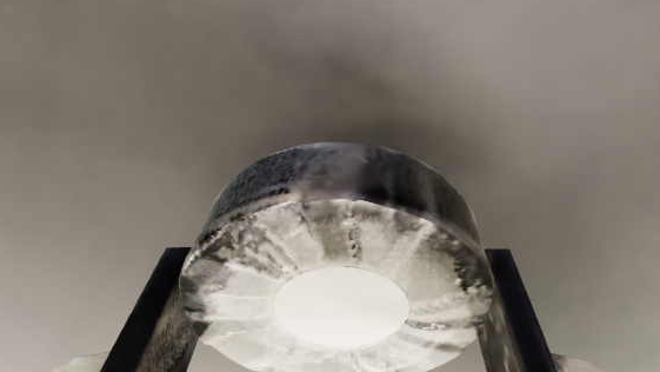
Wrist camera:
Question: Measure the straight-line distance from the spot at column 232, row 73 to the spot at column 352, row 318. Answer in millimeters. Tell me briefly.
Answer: Looks like 75 mm.

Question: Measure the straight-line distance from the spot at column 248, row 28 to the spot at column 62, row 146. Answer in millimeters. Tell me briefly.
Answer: Looks like 79 mm.

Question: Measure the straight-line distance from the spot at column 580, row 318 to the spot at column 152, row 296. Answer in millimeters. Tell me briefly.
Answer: Looks like 191 mm.

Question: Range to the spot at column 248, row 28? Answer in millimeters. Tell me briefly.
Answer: About 109 mm.

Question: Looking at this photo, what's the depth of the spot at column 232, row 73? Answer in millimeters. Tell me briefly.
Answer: Looks like 119 mm.

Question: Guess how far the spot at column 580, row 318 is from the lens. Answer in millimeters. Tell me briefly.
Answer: Maybe 193 mm.

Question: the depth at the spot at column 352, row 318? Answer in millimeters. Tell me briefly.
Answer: The depth is 98 mm.

